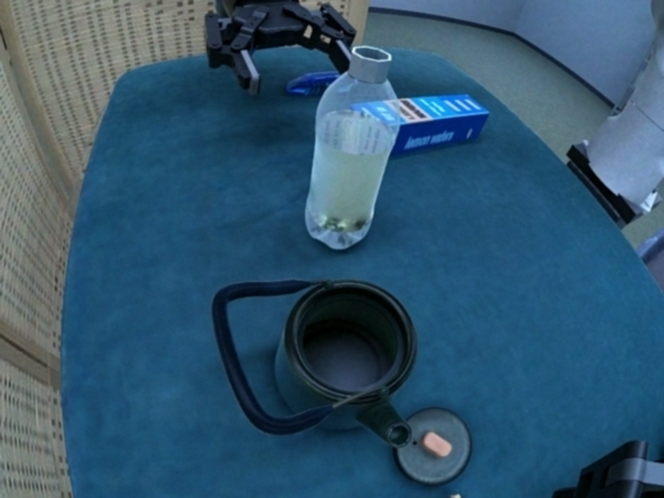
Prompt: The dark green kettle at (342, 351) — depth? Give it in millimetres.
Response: 240 millimetres

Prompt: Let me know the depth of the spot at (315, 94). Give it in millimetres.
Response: 472 millimetres

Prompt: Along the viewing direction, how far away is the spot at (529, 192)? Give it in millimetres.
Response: 402 millimetres

